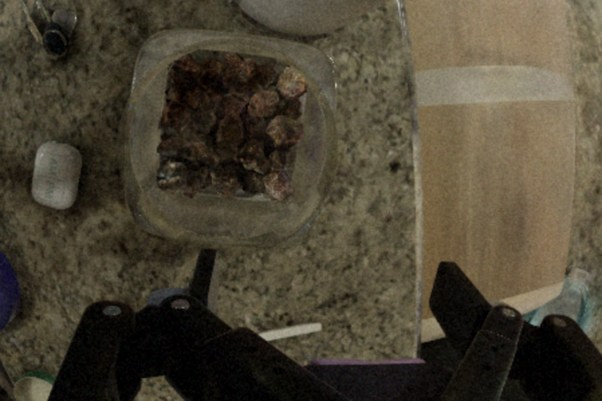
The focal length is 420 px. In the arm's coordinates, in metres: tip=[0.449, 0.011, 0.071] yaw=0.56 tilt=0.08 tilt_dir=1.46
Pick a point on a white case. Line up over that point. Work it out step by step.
White case: pixel (58, 180)
Going straight down, the gripper lands at: (301, 215)
Offset right in the image ≈ -0.195 m
Offset up in the image ≈ -0.014 m, ignoring height (the point only appears above the landing spot because of the viewpoint)
Image right, in the arm's axes = (cos(yaw), sin(yaw)) = (cos(0.56), sin(0.56)) = (0.847, 0.531)
Image up, in the arm's axes = (-sin(yaw), cos(yaw)) = (-0.531, 0.847)
Move = offset right · image right + offset up · image up = -0.195 · (0.847, 0.531) + (-0.014) · (-0.531, 0.847) = (-0.158, -0.115) m
Target = tip + move = (0.449, 0.011) + (-0.158, -0.115) = (0.291, -0.104) m
Length of the move = √((-0.158)² + (-0.115)²) = 0.195 m
Already lined up (within 0.02 m)? 0.195 ≥ 0.02, so no
